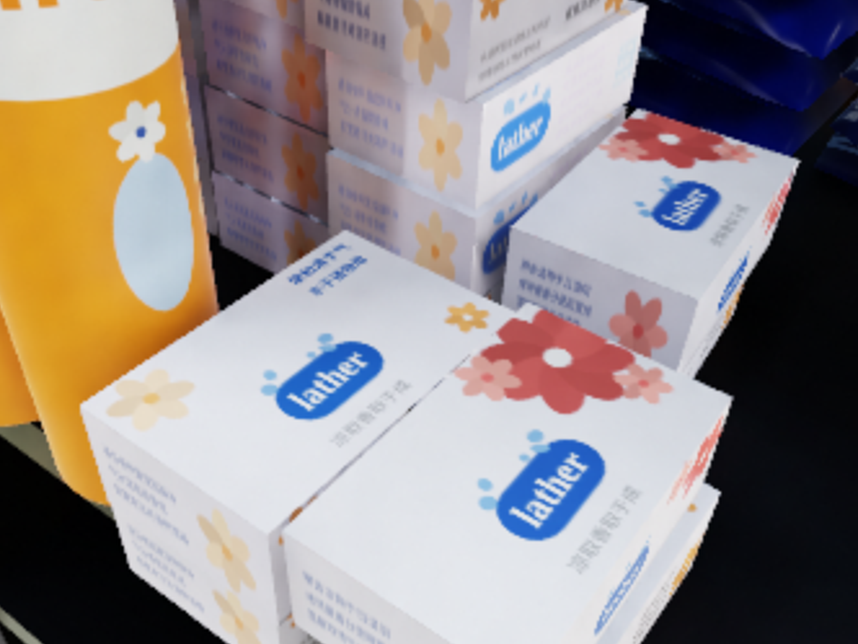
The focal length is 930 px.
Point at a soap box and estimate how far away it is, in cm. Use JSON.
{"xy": [469, 622], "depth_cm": 18.0}
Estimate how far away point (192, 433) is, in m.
0.21
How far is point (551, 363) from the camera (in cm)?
23.5
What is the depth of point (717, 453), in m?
0.31
